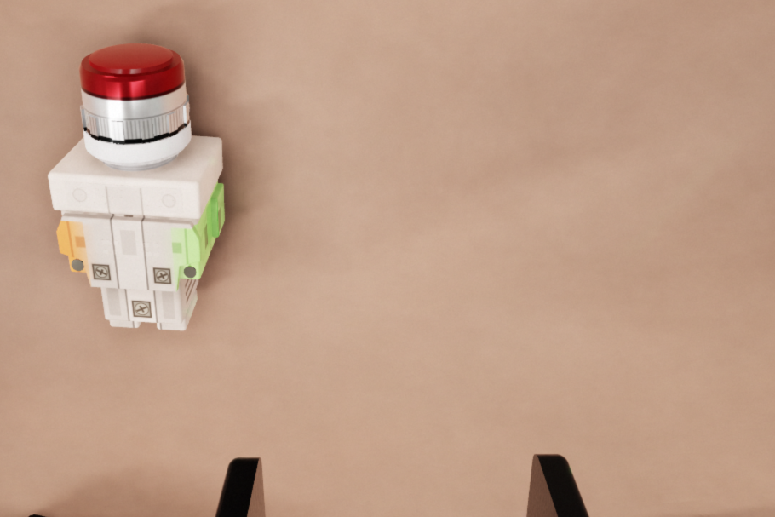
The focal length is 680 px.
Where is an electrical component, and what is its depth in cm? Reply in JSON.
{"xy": [160, 191], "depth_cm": 17.0}
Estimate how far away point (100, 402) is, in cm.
23.5
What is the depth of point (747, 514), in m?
0.25
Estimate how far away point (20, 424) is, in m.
0.24
